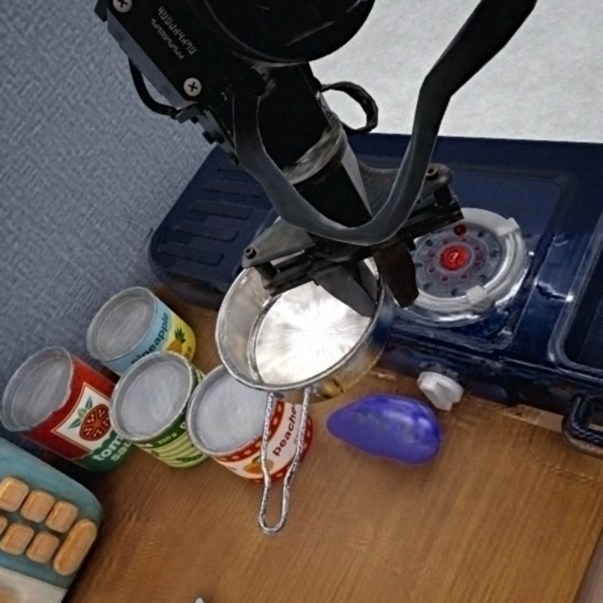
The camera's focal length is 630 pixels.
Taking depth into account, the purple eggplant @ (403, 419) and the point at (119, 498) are 237 mm apart.
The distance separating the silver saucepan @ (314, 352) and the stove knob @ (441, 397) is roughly 90 mm.
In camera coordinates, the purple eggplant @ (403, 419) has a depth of 363 mm.
